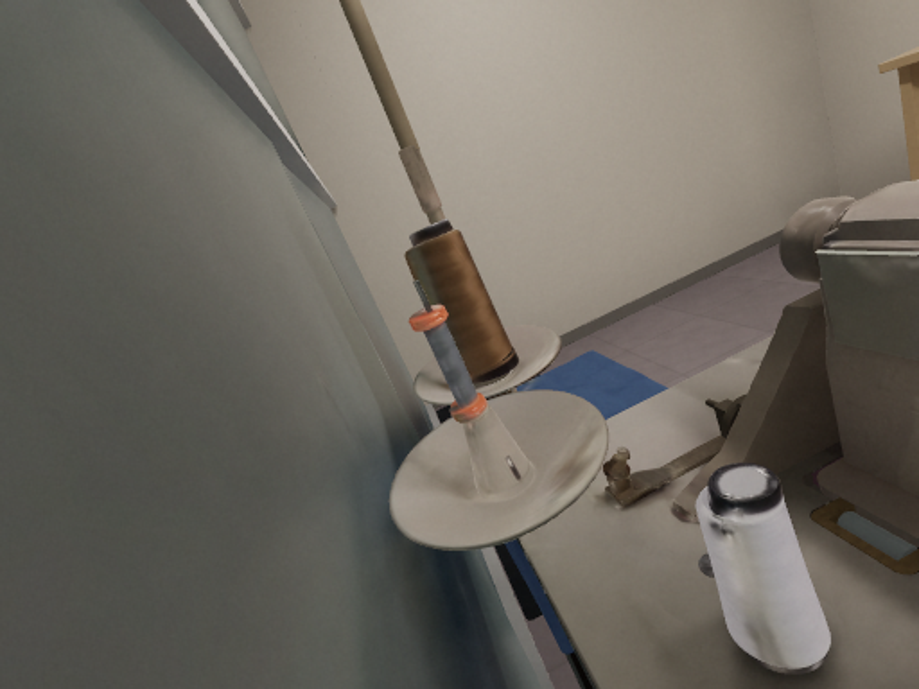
How long is the white cylinder at (751,555), as best you can tell? Tell me briefly.
Probably 0.127 metres.

How wide is the white cylinder at (751,555), for grasping purposes? Tell me briefly.
Just about 0.049 metres.

how far away is the thin grey thread spool at (446,347) from the camera in this shot
Answer in a sentence.
That's 0.233 metres.

